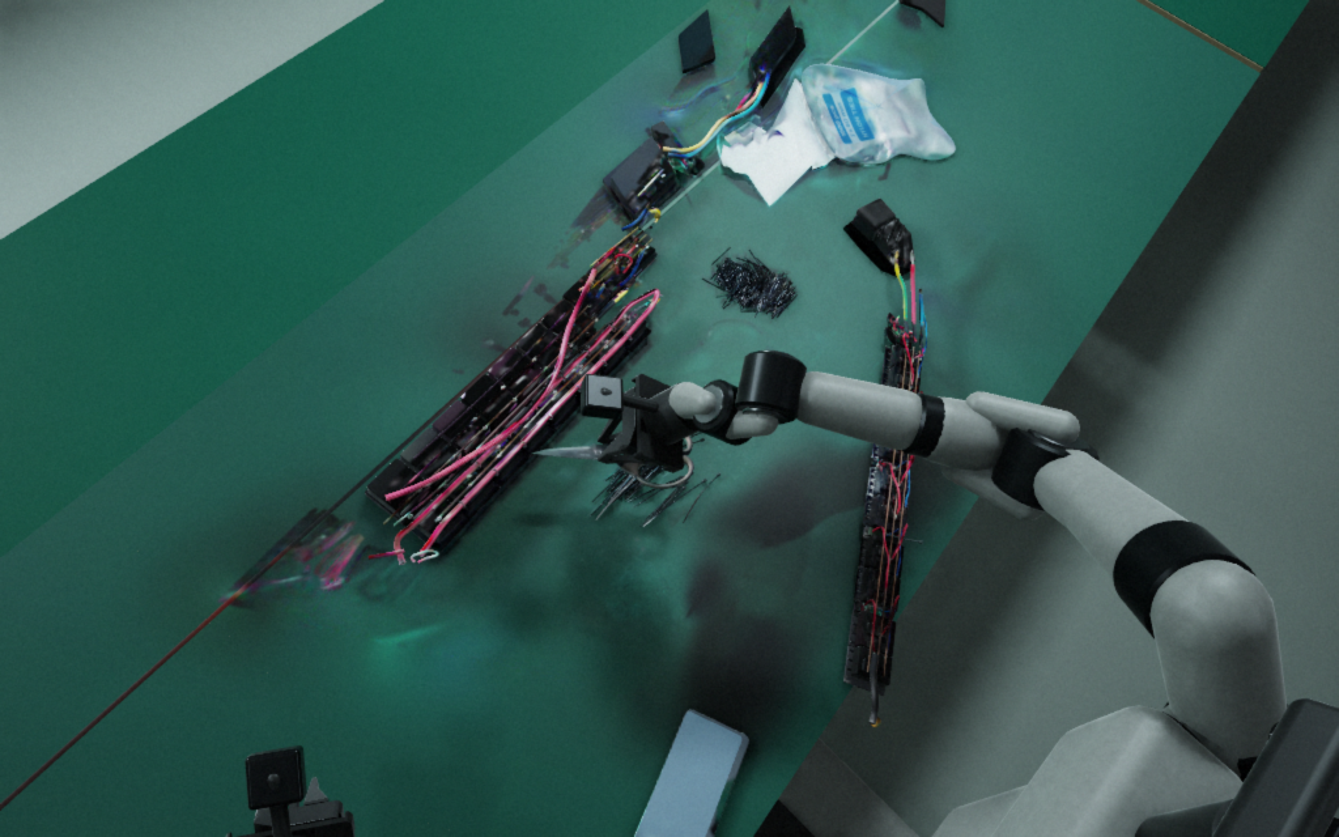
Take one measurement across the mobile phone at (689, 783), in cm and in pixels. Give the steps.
True size ≈ 7.8 cm
Endpoints: (660, 771), (728, 799)
Apparent size = √((728 - 660)² + (799 - 771)²) = 74 px
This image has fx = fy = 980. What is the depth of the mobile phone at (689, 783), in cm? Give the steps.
Depth = focal length × true size / apparent size = 980 × 7.8 / 74 = 103.3 cm
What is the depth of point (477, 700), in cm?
107.1
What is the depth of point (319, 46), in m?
1.493
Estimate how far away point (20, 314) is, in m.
1.209
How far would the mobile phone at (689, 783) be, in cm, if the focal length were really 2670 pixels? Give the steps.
Depth = focal length × true size / apparent size = 2670 × 7.8 / 74 = 281.4 cm
